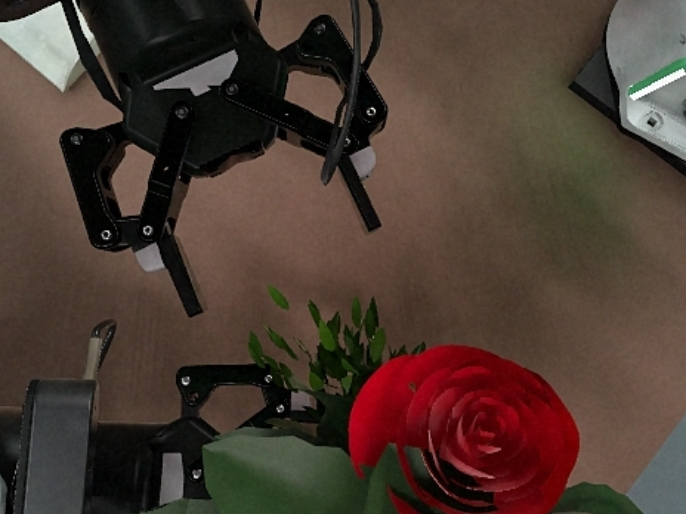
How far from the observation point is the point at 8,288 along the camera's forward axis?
0.547m

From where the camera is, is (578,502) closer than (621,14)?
Yes

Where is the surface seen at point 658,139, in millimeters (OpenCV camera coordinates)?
(260, -97, 575)

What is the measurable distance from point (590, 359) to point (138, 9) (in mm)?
435

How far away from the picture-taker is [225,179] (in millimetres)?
571

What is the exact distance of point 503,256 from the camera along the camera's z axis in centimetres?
57.5

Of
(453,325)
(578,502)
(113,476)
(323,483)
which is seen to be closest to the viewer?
(323,483)

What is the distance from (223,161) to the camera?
328mm

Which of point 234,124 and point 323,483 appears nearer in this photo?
point 323,483

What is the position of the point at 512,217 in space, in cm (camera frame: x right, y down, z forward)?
(14.1, -3.3, 58.1)

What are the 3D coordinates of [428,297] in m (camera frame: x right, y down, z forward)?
(0.069, 0.033, 0.566)

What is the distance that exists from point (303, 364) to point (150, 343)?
12.2 cm

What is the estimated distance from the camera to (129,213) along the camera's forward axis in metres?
0.562

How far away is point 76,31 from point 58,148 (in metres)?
0.294

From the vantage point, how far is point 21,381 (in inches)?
21.13

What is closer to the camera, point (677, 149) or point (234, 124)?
point (234, 124)

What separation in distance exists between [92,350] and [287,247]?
193mm

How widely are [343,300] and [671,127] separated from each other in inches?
11.88

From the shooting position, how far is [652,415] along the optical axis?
0.561 meters

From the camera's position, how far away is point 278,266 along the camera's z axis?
563 mm

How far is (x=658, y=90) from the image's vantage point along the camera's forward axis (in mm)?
551

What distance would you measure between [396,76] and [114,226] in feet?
1.125

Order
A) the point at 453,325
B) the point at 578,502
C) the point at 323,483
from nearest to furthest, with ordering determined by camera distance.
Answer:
the point at 323,483, the point at 578,502, the point at 453,325
